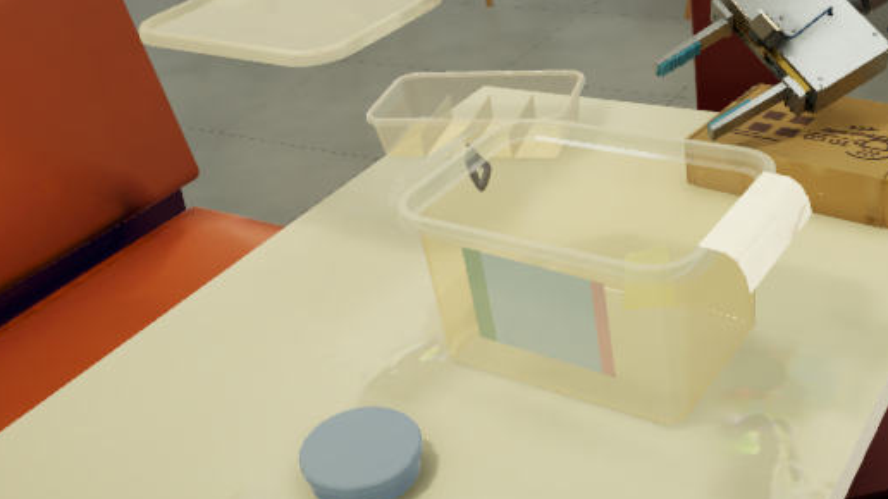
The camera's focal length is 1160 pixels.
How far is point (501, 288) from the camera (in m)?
0.855
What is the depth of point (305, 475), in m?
0.800
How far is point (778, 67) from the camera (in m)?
1.098
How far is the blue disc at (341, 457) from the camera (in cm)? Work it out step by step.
Physical size ~ 8.5 cm
Edges: (299, 457), (419, 457)
Size in pixels = 419 - 299 = 120 px
Depth = focal length * physical size / size in pixels = 1160 * 8.5 / 120 = 82.2 cm
